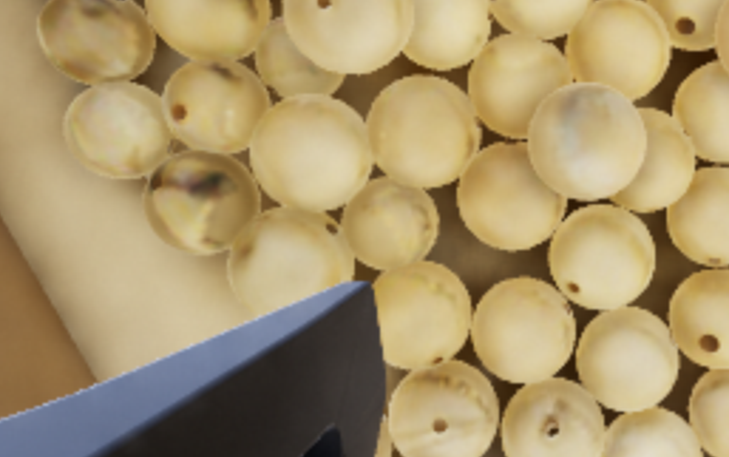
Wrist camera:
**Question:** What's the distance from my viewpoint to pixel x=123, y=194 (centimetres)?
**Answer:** Somewhere near 21.4cm.

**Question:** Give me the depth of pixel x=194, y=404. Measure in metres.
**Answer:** About 0.043m.

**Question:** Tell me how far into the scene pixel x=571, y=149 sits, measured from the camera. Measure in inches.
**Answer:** 6.2in or so.

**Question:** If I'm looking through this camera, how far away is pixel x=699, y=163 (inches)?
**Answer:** It's 7.8in away.

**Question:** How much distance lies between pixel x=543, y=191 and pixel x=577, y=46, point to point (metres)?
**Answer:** Close to 0.040m.

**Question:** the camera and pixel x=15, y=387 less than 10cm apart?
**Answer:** No.

